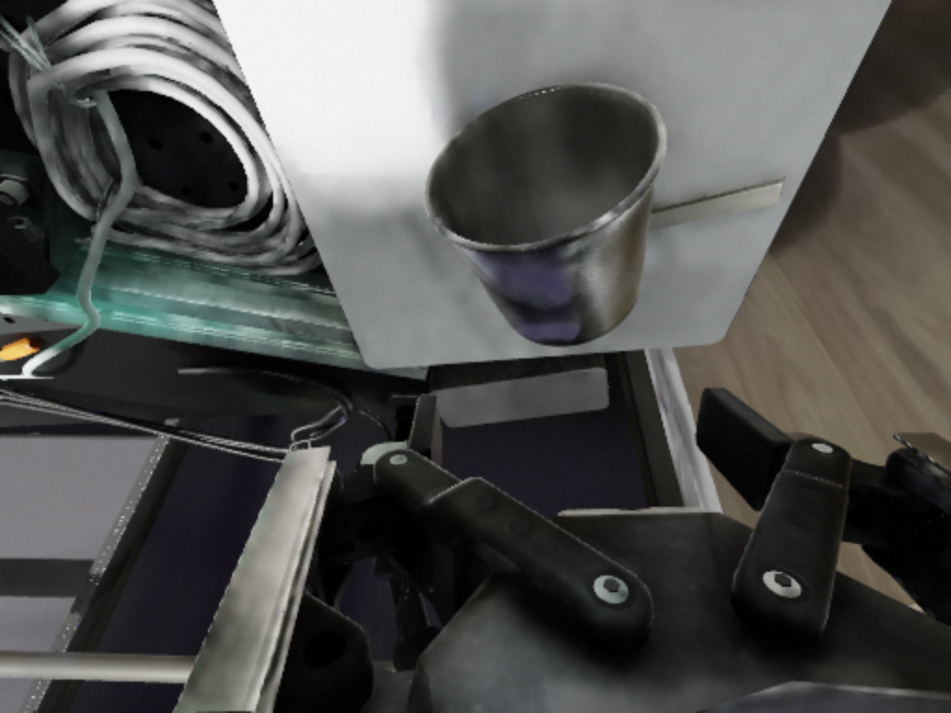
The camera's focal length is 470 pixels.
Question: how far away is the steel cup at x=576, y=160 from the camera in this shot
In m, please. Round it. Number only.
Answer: 0.17

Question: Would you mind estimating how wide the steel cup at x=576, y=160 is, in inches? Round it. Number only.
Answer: 3

